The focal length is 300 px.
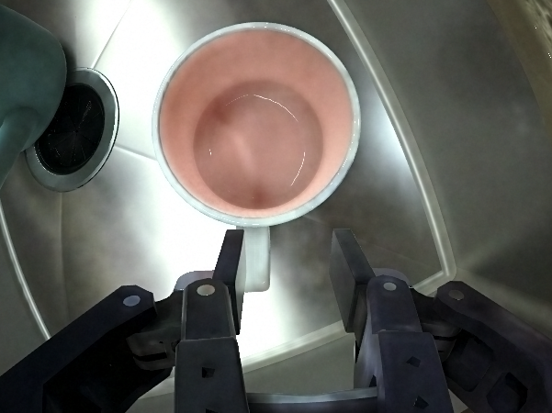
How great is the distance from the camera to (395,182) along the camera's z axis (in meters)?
0.228

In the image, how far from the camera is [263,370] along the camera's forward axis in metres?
0.214

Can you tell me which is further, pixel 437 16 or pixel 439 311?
pixel 437 16

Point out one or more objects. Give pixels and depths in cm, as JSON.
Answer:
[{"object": "mug", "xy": [224, 128], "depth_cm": 22.0}]

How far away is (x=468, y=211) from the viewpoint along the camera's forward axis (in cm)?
18.0

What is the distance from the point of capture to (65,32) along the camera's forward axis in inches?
8.69

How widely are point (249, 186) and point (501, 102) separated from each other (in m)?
0.173

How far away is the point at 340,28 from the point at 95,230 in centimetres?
27.1

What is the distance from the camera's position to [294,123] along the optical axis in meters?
0.220

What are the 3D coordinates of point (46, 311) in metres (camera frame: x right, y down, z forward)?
(-0.225, 0.103, 0.224)

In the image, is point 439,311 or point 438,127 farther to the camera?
point 438,127

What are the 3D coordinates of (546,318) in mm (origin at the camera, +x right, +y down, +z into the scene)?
(154, 63, 114)

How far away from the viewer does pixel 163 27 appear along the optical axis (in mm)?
224

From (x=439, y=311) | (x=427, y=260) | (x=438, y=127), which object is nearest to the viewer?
(x=439, y=311)

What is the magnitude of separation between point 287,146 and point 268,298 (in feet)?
0.386

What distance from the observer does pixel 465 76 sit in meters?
0.132

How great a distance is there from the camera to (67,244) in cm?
22.7

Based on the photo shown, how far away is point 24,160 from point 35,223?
0.066 meters
